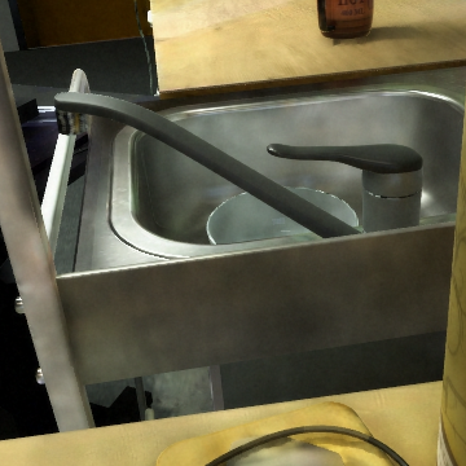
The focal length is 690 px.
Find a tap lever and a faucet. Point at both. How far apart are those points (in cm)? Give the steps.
Tap lever: at (394, 155), depth ≈ 49.0 cm
Faucet: at (260, 184), depth ≈ 53.0 cm
Offset across the image ≈ 9.6 cm
Depth offset = 53.0 − 49.0 = 4.0 cm
Straight-line distance = √(offset across the image² + depth offset²) = √(9.6² + 4.0²) = 10.4 cm
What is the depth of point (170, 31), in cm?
127.9
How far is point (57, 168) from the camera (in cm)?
60.9
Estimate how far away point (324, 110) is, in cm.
92.4
